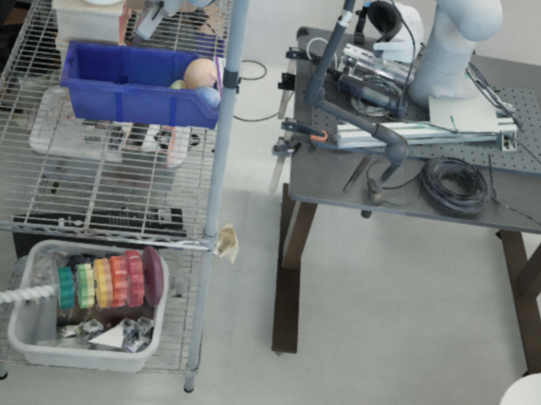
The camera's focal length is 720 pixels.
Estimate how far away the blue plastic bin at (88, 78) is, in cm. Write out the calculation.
Real size ≈ 17.4 cm
Edge pixels: (137, 123), (144, 47)
Size in pixels = √((144 − 137)² + (123 − 47)²) = 76 px
Depth = focal length × real size ÷ size in pixels = 720 × 17.4 ÷ 76 = 164.8 cm
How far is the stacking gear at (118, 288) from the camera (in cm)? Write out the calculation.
Real size ≈ 12.4 cm
Edge pixels: (116, 256), (120, 306)
Size in pixels = √((120 − 116)² + (306 − 256)²) = 50 px
Depth = focal length × real size ÷ size in pixels = 720 × 12.4 ÷ 50 = 178.6 cm
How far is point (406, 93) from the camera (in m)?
1.844
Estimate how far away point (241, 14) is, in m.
1.082
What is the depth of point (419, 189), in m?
1.624
